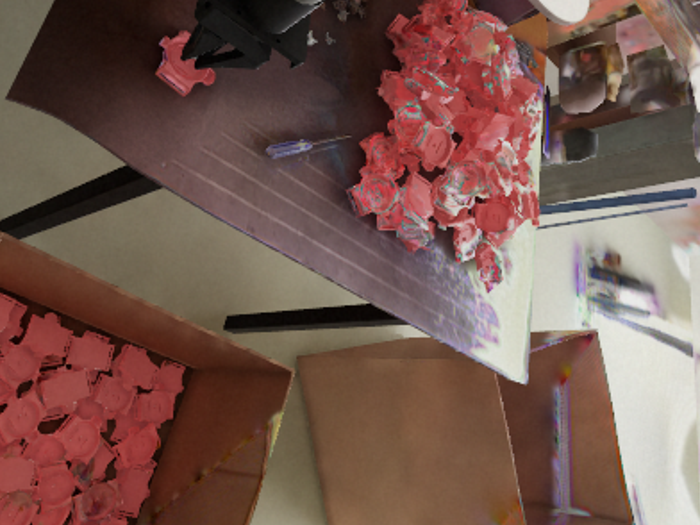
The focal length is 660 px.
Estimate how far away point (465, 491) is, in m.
1.168
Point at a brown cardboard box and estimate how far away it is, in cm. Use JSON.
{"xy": [450, 422], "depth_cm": 118.0}
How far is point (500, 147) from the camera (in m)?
0.819
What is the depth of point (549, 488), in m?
1.467
